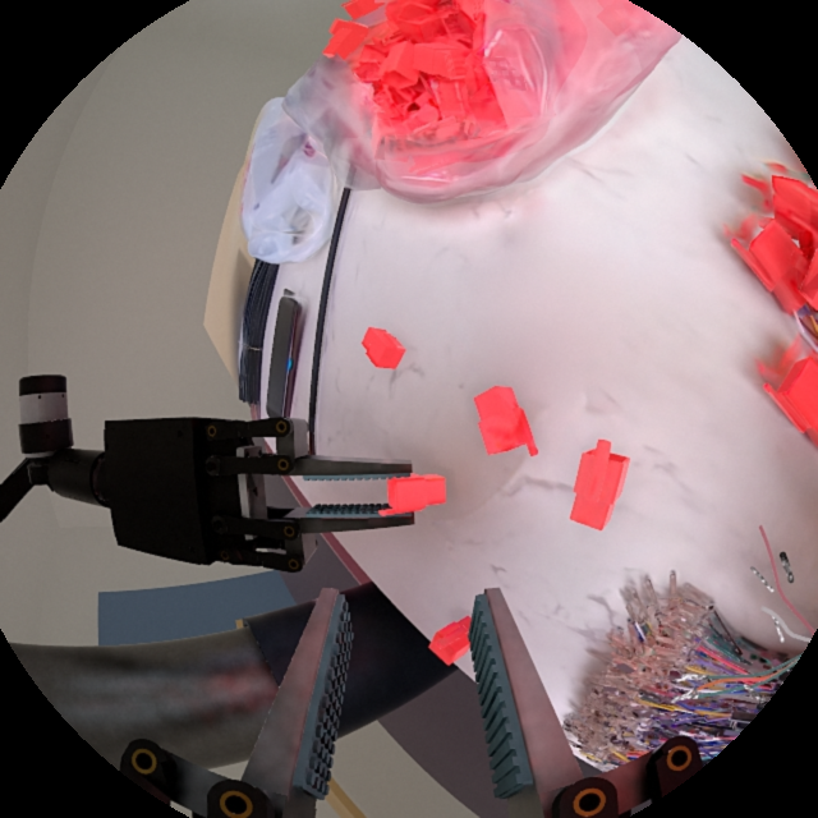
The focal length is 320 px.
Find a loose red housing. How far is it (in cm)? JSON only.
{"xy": [504, 418], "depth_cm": 13.7}
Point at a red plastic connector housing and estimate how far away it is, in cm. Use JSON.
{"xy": [601, 501], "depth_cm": 10.4}
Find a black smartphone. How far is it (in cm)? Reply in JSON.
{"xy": [295, 315], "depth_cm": 33.9}
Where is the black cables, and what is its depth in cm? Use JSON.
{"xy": [258, 320], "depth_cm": 48.1}
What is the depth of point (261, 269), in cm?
45.5
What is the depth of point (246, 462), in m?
0.159
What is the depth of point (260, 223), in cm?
34.6
